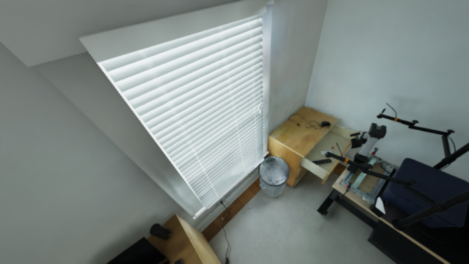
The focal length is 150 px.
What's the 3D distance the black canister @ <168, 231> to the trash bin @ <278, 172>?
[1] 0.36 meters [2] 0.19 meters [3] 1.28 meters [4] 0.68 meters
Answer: 3
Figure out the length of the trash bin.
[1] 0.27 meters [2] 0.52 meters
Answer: 2
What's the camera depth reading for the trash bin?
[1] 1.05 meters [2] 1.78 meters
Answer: 2
